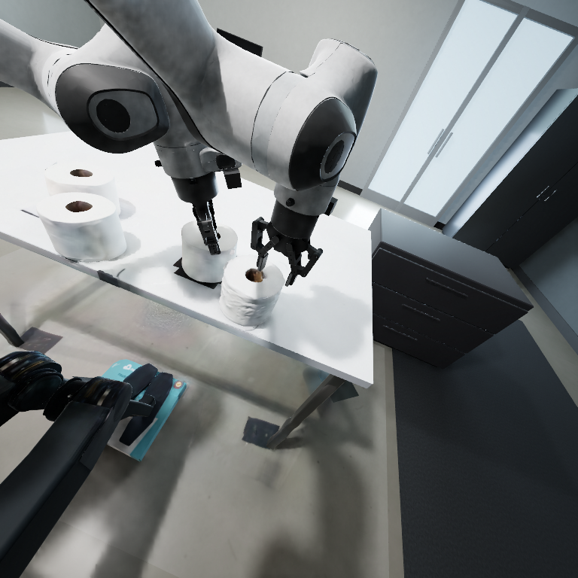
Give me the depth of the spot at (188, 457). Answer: 933mm
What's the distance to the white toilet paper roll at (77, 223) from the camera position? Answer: 467mm
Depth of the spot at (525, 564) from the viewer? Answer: 1002mm
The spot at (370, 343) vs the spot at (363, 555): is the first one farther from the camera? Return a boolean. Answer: false
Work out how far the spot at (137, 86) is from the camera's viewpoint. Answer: 276mm
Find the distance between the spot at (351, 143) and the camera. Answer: 263mm
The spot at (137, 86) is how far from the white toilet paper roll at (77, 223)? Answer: 321mm
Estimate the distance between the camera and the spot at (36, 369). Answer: 541mm
